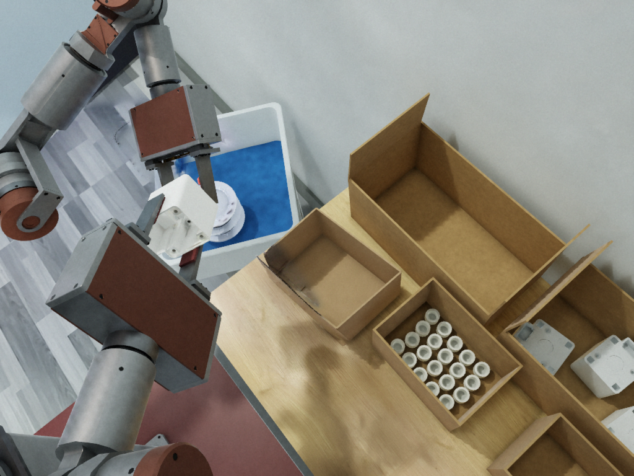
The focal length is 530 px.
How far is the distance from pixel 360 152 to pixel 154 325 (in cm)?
36.8

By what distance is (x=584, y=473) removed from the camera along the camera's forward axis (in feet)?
2.280

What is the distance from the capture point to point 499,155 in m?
0.720

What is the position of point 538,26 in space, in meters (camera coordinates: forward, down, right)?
(0.523, -0.208, 0.219)

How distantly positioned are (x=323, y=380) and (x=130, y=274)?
0.403 m

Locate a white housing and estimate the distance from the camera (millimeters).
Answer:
[596, 372], 689 millimeters

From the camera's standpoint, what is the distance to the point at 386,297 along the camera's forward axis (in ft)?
2.509

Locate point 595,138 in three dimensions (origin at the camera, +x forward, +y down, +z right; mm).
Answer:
(558, -105, 294)

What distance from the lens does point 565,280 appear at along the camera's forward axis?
613mm

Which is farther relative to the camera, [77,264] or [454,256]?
[454,256]

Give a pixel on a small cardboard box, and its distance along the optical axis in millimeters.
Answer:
(331, 267), 842 millimeters

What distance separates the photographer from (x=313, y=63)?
3.358 ft

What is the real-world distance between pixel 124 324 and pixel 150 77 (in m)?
0.462

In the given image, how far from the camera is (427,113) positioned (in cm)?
80.0

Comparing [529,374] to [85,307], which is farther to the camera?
[529,374]

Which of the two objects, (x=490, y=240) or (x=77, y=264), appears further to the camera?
(x=490, y=240)

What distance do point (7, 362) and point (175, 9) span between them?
121.2cm

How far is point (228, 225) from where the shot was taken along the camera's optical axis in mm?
1251

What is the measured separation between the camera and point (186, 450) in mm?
337
